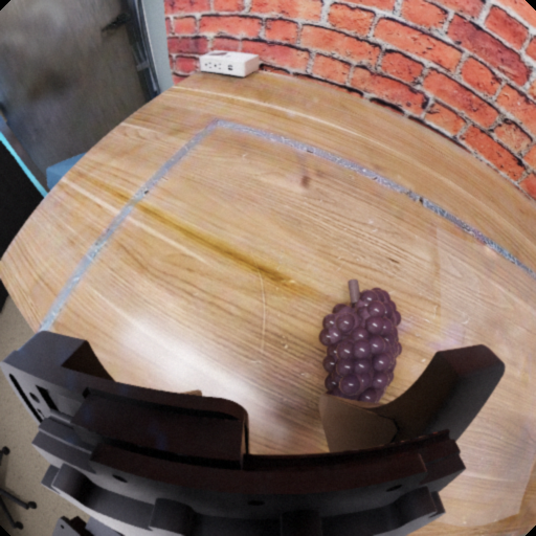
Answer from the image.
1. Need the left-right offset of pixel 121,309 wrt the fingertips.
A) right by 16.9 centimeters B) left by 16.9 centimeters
B)
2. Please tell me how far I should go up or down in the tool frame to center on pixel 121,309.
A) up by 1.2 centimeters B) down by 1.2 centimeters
B)
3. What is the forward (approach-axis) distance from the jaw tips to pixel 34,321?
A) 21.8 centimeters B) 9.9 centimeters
B)
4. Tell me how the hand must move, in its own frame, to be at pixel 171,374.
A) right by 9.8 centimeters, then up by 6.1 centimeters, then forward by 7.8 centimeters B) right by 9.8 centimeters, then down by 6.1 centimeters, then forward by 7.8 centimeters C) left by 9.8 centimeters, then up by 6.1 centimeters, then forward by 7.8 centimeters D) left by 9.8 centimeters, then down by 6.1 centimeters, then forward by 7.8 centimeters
D)
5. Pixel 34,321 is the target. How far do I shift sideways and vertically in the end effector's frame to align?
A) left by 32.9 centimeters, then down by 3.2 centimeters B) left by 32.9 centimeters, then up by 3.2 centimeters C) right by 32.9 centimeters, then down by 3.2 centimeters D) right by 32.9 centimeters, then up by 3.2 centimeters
A)
